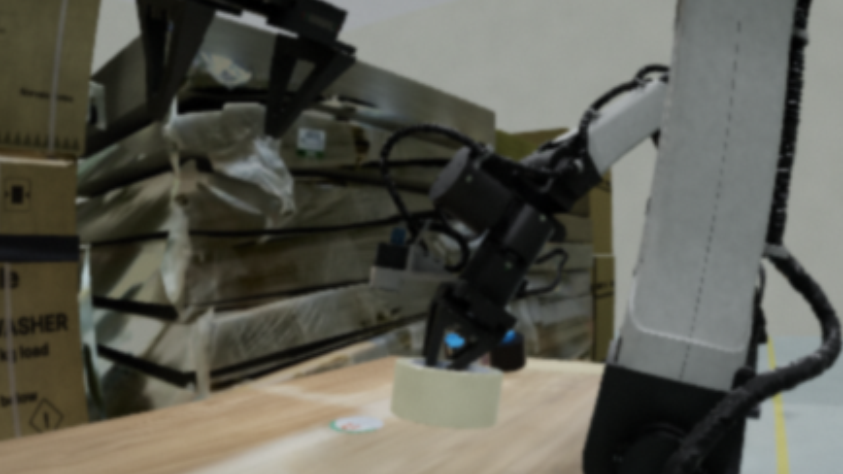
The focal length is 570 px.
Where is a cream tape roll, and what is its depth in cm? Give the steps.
Location: (430, 395)
Edge pixels: (392, 387), (499, 400)
Span in pixels = √((499 - 392)² + (400 - 387)²) = 108 px
Physical span ≈ 9.6 cm
Depth = focal length × physical span / span in pixels = 570 × 9.6 / 108 = 50.7 cm
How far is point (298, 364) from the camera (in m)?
1.361
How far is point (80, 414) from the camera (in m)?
1.067
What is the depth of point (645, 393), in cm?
21.5
